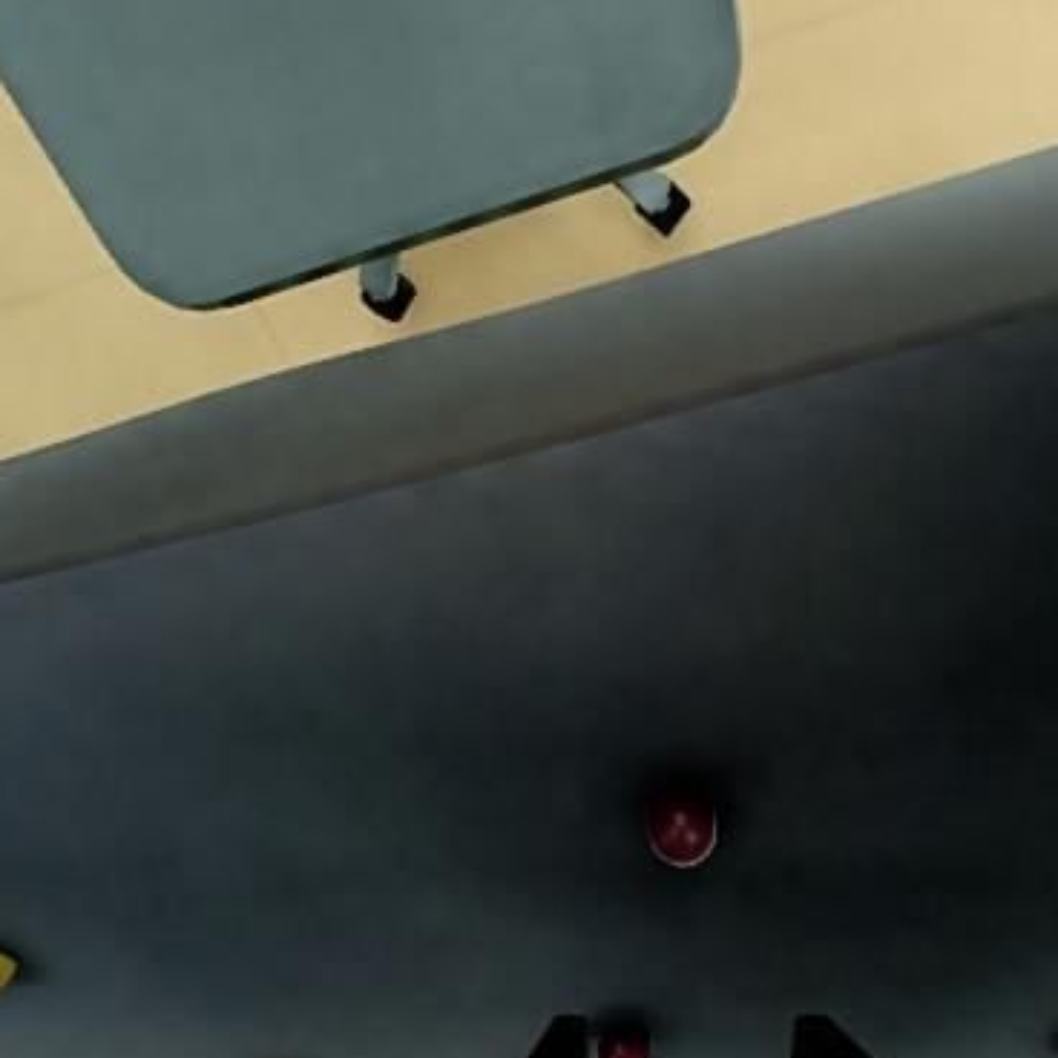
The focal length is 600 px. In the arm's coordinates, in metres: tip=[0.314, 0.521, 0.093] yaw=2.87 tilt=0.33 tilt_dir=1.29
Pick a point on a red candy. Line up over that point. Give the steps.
Red candy: at (674, 826)
Where the gripper would land: (667, 764)
Gap right in the image: about 0.000 m
Gap up in the image: about -0.005 m
Image right, in the arm's axes = (cos(yaw), sin(yaw)) = (cos(2.87), sin(2.87)) = (-0.963, 0.268)
Image up, in the arm's axes = (-sin(yaw), cos(yaw)) = (-0.268, -0.963)
Move = gap right * image right + gap up * image up = 0.000 * (-0.963, 0.268) + (-0.005) * (-0.268, -0.963) = (0.001, 0.005) m
Target = tip + move = (0.314, 0.521) + (0.001, 0.005) = (0.315, 0.526) m
Length of the move = sqrt(0.001^2 + 0.005^2) = 0.005 m
Already lined up (within 0.02 m)? 0.005 < 0.02, so yes
